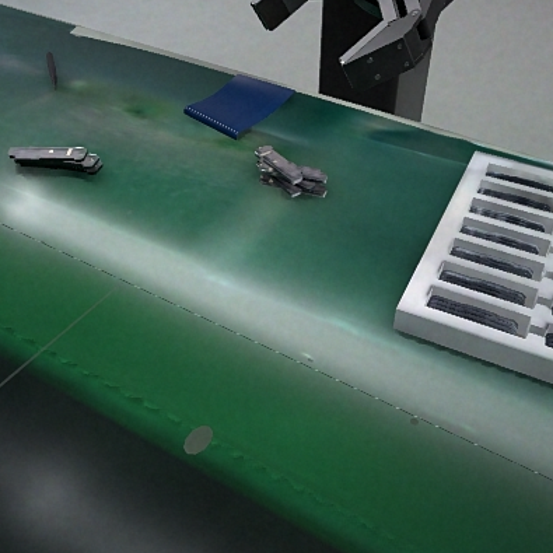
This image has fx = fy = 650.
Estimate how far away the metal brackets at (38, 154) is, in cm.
64.2
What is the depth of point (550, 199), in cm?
62.2
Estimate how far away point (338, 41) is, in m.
1.09
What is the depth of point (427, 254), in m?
0.55
